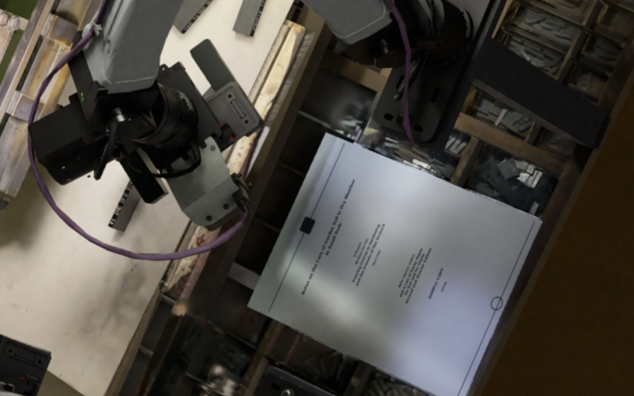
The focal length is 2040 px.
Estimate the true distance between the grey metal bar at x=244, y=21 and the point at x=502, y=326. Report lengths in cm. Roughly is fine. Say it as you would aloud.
forty-seven centimetres
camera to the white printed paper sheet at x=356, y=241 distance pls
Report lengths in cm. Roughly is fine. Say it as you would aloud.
two hundred thirty-four centimetres
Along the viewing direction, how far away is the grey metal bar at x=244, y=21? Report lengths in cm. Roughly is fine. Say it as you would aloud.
two hundred seven centimetres
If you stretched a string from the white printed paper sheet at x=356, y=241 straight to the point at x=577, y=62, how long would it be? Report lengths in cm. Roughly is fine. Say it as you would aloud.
thirty-two centimetres
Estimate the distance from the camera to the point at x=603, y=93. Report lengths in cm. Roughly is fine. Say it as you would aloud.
two hundred twenty-seven centimetres
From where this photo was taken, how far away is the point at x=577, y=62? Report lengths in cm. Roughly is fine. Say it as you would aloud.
two hundred twenty-nine centimetres
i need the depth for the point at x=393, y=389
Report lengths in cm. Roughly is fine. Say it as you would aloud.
two hundred thirty-three centimetres
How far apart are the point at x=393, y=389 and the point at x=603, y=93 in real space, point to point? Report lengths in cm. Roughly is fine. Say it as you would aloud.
forty-one centimetres
